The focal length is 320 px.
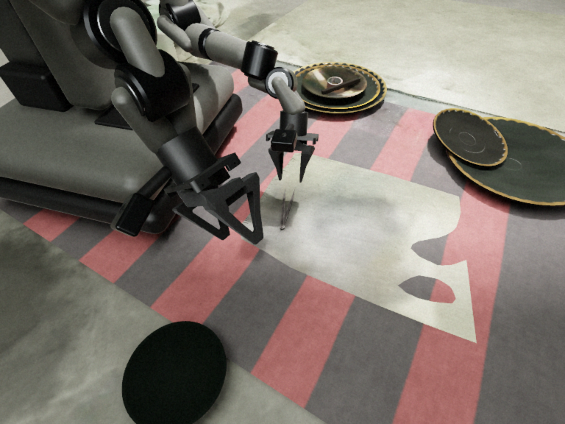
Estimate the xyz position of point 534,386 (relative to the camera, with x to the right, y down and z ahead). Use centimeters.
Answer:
(40.2, 27.7, 50.9)

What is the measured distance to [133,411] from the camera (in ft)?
1.544

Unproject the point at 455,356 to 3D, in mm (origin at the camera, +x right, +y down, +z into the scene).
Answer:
(292, 245, 541)

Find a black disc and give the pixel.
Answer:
[196,361]

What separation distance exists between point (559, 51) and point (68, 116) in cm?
171.1

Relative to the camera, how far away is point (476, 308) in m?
0.595

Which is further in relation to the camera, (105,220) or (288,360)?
(105,220)

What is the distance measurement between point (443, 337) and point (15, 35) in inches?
38.61

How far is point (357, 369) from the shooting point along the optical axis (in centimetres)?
53.2

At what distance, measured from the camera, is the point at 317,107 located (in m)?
1.000

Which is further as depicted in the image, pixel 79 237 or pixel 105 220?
pixel 79 237

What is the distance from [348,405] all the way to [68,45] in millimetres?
770

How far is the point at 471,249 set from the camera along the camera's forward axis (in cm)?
67.8

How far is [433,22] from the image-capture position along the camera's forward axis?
1.489 m

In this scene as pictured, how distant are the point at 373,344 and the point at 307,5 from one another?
1.734m

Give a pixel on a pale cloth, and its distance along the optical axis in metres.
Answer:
(374, 227), 0.721 metres

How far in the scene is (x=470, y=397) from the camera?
0.501m

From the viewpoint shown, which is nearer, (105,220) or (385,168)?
(105,220)

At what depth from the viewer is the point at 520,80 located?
3.687 feet

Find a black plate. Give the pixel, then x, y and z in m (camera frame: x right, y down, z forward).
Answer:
(455, 130), at (0.479, -0.225, 0.884)
